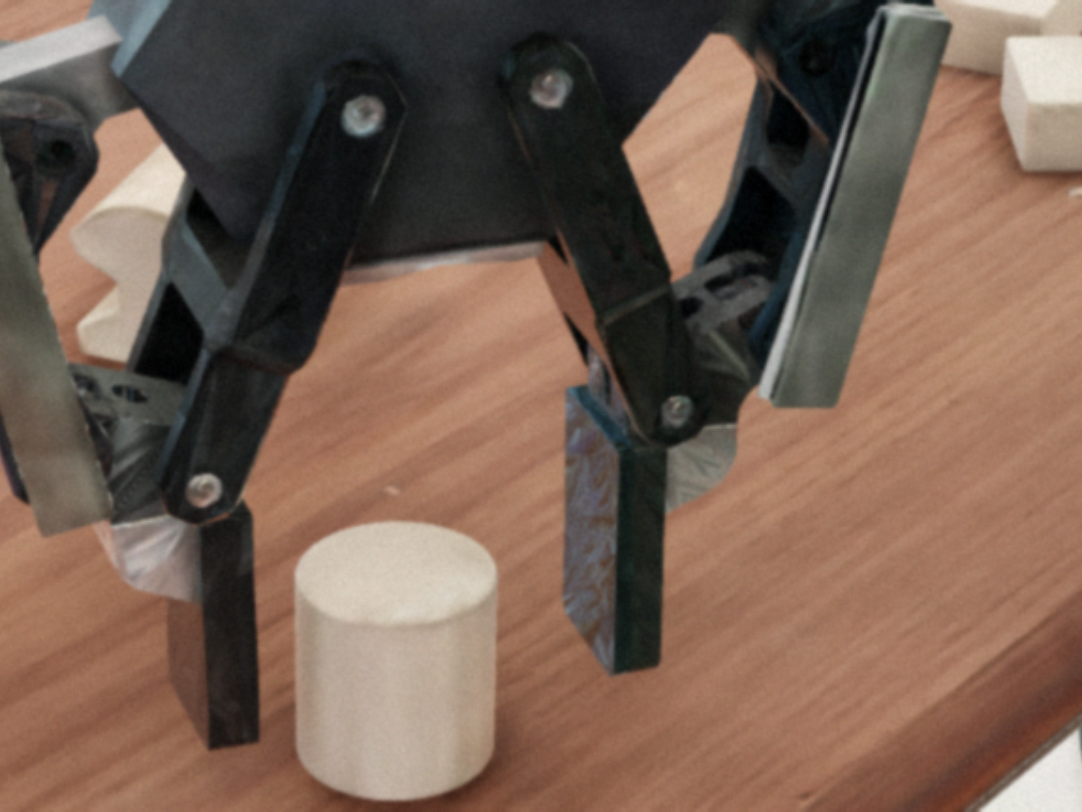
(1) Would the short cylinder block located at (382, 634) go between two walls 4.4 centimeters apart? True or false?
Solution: True.
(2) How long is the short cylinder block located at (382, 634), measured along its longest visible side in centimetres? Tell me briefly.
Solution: Probably 4.0 centimeters.
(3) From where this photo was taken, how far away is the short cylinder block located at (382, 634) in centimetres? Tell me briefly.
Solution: Somewhere near 57.1 centimeters.
